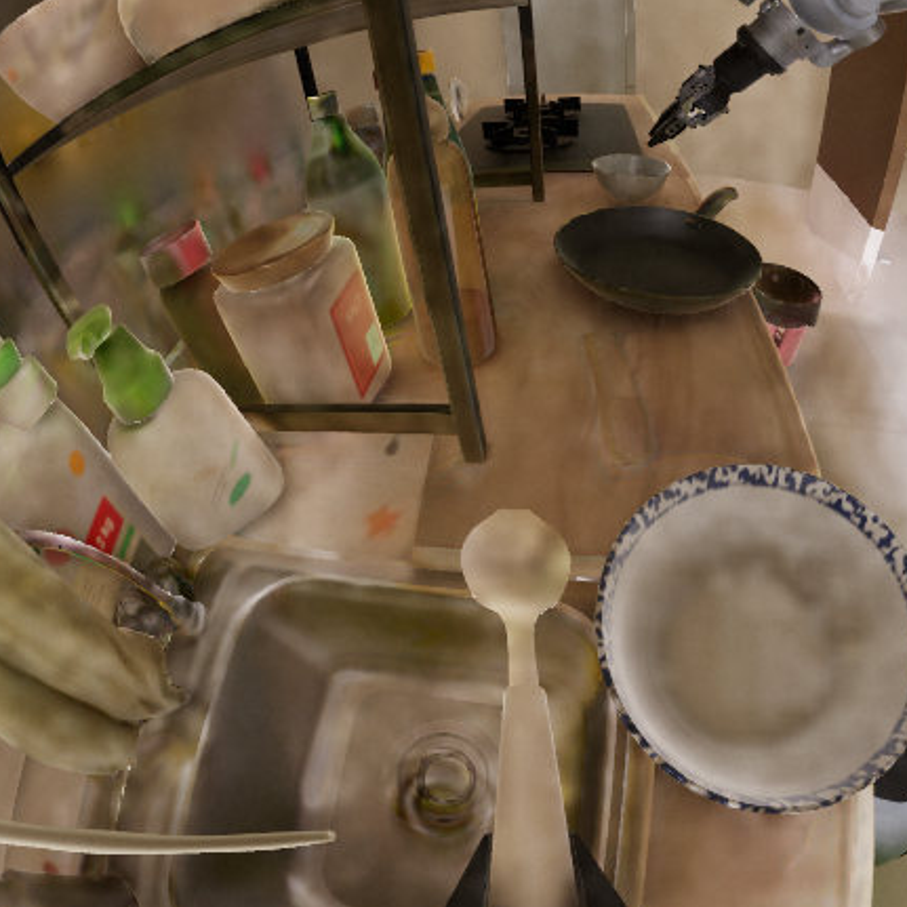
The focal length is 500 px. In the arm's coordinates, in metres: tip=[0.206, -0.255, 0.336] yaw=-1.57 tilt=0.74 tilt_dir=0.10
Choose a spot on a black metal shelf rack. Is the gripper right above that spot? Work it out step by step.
Black metal shelf rack: at (384, 15)
Where the gripper would land: (553, 815)
Gap right in the picture ≈ -0.045 m
Gap up in the picture ≈ 0.227 m
Picture right, in the arm's axes = (cos(yaw), sin(yaw)) = (cos(-1.57), sin(-1.57)) = (0.001, -1.000)
Picture up, in the arm's axes = (-sin(yaw), cos(yaw)) = (1.000, 0.001)
Move = gap right × picture right + gap up × picture up = -0.045 × (0.001, -1.000) + 0.227 × (1.000, 0.001) = (0.227, 0.045) m
Target = tip + move = (0.206, -0.255) + (0.227, 0.045) = (0.433, -0.210) m
Length of the move = √(0.227² + 0.045²) = 0.231 m
Lined up (within 0.02 m)? 0.231 ≥ 0.02, so no
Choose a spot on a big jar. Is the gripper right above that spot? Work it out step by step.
Big jar: at (266, 308)
Where the gripper would land: (553, 815)
Gap right in the picture ≈ -0.175 m
Gap up in the picture ≈ 0.276 m
Picture right, in the arm's axes = (cos(yaw), sin(yaw)) = (cos(-1.57), sin(-1.57)) = (0.001, -1.000)
Picture up, in the arm's axes = (-sin(yaw), cos(yaw)) = (1.000, 0.001)
Move = gap right × picture right + gap up × picture up = -0.175 × (0.001, -1.000) + 0.276 × (1.000, 0.001) = (0.276, 0.175) m
Target = tip + move = (0.206, -0.255) + (0.276, 0.175) = (0.482, -0.080) m
Length of the move = √(0.276² + 0.175²) = 0.327 m
Lined up (within 0.02 m)? 0.327 ≥ 0.02, so no
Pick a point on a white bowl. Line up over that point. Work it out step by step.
White bowl: at (733, 682)
Where the gripper would land: (553, 815)
Gap right in the picture ≈ 0.101 m
Gap up in the picture ≈ 0.064 m
Picture right, in the arm's axes = (cos(yaw), sin(yaw)) = (cos(-1.57), sin(-1.57)) = (0.001, -1.000)
Picture up, in the arm's axes = (-sin(yaw), cos(yaw)) = (1.000, 0.001)
Move = gap right × picture right + gap up × picture up = 0.101 × (0.001, -1.000) + 0.064 × (1.000, 0.001) = (0.064, -0.101) m
Target = tip + move = (0.206, -0.255) + (0.064, -0.101) = (0.270, -0.356) m
Length of the move = √(0.064² + (-0.101)²) = 0.120 m
Lined up already (within 0.02 m)? 0.120 ≥ 0.02, so no
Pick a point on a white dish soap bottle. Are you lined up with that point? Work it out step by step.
White dish soap bottle: at (177, 415)
Where the gripper would land: (553, 815)
Gap right in the picture ≈ -0.214 m
Gap up in the picture ≈ 0.192 m
Picture right, in the arm's axes = (cos(yaw), sin(yaw)) = (cos(-1.57), sin(-1.57)) = (0.001, -1.000)
Picture up, in the arm's axes = (-sin(yaw), cos(yaw)) = (1.000, 0.001)
Move = gap right × picture right + gap up × picture up = -0.214 × (0.001, -1.000) + 0.192 × (1.000, 0.001) = (0.192, 0.214) m
Target = tip + move = (0.206, -0.255) + (0.192, 0.214) = (0.398, -0.041) m
Length of the move = √(0.192² + 0.214²) = 0.288 m
Lined up (within 0.02 m)? 0.288 ≥ 0.02, so no
